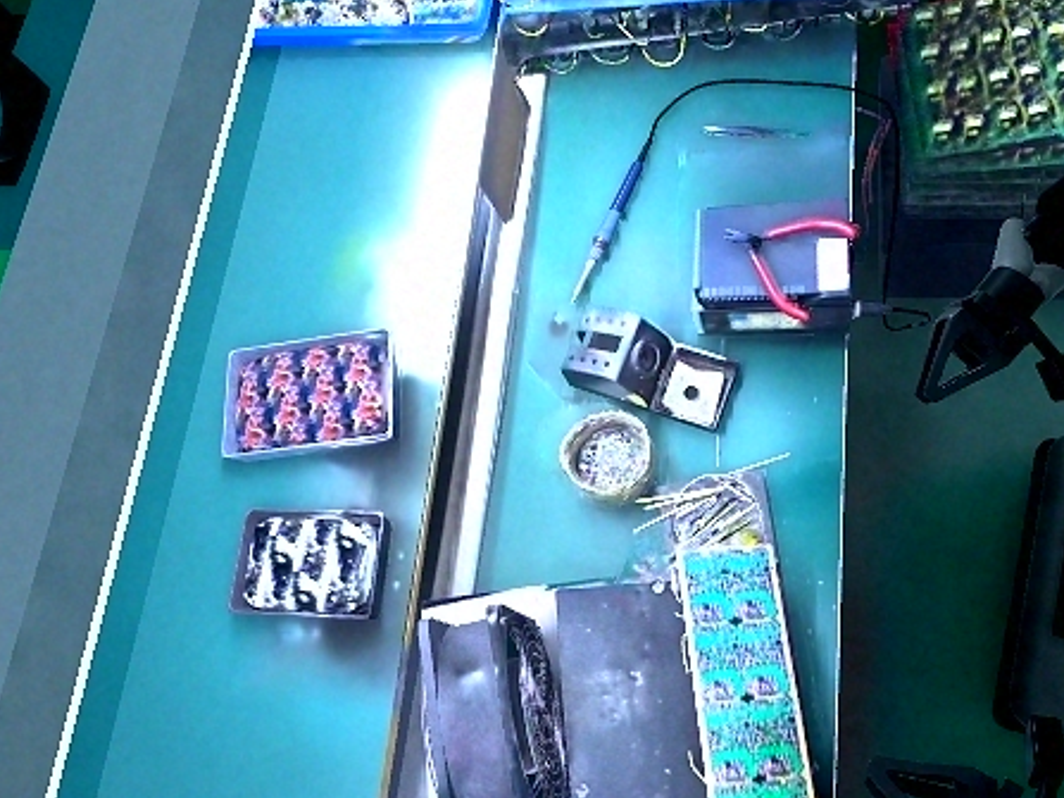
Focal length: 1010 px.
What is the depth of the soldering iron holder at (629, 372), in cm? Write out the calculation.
True size: about 18.9 cm
Edges: (574, 338), (730, 390)
Size in the image = sqrt((730 - 574)^2 + (390 - 338)^2) = 164 px
Depth = focal length * true size / size in the image = 1010 * 18.9 / 164 = 116.4 cm
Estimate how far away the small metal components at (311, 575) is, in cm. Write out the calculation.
True size: about 9.4 cm
Edges: (311, 519), (311, 612)
Size in the image = 612 - 519 = 93 px
Depth = focal length * true size / size in the image = 1010 * 9.4 / 93 = 102.1 cm
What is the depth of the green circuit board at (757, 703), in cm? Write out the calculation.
True size: about 10.1 cm
Edges: (697, 714), (797, 697)
Size in the image = sqrt((797 - 697)^2 + (714 - 697)^2) = 101 px
Depth = focal length * true size / size in the image = 1010 * 10.1 / 101 = 101.0 cm
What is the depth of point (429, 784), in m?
0.97
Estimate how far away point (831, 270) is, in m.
1.08
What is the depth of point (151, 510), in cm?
112.1
